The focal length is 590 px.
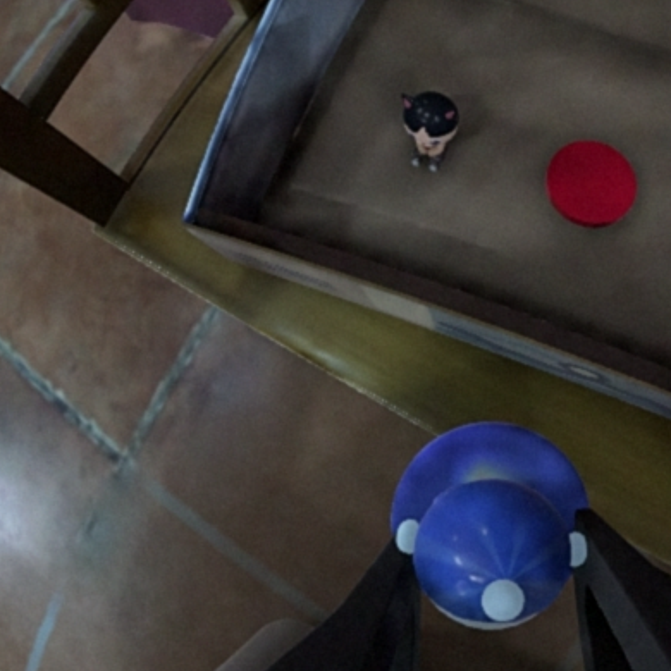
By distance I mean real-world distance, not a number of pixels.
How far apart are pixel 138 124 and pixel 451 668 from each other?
798mm

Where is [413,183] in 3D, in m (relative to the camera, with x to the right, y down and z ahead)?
(0.037, -0.076, 0.287)

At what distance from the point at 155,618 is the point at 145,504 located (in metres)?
0.14

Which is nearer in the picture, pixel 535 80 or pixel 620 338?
pixel 620 338

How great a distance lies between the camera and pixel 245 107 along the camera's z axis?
0.25 m

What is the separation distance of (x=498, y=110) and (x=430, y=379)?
143 mm

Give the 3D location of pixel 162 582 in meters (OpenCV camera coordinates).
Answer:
(-0.221, 0.295, 0.668)

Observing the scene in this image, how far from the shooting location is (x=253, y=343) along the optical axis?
68.2cm

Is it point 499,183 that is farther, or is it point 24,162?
point 499,183

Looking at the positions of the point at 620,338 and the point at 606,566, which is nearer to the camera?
the point at 606,566

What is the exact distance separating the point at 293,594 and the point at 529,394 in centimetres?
47.7

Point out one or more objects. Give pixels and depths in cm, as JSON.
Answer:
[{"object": "black haired figurine", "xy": [424, 114], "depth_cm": 24.9}]

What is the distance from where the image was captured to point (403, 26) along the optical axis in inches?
11.98

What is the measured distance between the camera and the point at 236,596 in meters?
0.65

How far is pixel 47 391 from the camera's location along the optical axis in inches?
29.18

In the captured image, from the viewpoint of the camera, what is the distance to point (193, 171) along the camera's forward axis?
319 mm

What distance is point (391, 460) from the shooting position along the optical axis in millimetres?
628

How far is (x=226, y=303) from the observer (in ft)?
0.99
